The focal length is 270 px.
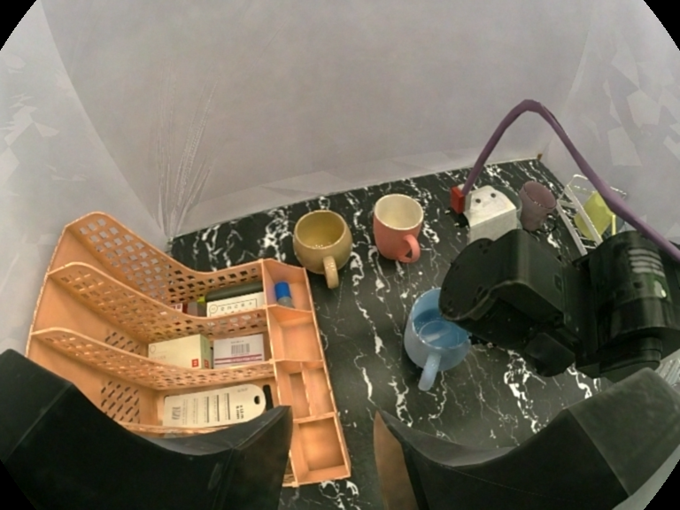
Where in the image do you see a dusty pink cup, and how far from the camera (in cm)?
(541, 201), 52.1 cm

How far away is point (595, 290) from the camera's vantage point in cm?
11.7

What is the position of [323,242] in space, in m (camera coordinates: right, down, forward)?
(-0.032, -0.025, 0.528)

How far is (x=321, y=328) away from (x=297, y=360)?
0.340ft

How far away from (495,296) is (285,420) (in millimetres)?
117

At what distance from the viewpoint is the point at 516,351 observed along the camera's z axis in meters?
0.17

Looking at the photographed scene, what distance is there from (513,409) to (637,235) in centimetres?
36.6

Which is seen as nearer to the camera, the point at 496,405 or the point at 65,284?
the point at 65,284

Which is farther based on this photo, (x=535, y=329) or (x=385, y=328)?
(x=385, y=328)

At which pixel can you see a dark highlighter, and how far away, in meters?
(232,292), 0.435 meters

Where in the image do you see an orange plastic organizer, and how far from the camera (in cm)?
(316, 438), 33.5 cm

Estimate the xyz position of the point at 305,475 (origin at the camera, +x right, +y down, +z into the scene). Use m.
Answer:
(-0.045, 0.289, 0.274)

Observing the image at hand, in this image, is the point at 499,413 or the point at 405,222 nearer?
the point at 499,413

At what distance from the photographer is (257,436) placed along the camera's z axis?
63 mm

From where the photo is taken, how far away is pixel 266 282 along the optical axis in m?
0.41

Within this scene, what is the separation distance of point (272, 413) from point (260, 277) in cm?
37.5

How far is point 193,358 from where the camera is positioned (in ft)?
1.16

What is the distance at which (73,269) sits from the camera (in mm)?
207

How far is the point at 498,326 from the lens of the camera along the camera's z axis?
0.13m

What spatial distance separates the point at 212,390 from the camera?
36.9 cm
